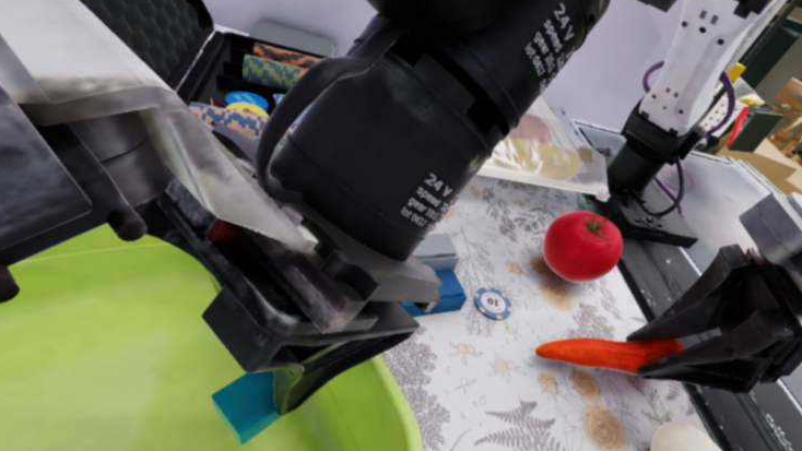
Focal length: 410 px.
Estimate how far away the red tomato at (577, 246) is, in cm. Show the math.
Real span ≈ 8.0 cm
Opposite edges: (543, 246), (622, 246)
Apparent span = 622 − 543 = 79 px
Depth = focal length × real span ÷ apparent span = 410 × 8.0 ÷ 79 = 41.5 cm
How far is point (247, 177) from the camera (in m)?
0.077
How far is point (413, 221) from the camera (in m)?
0.128
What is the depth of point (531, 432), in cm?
31.9
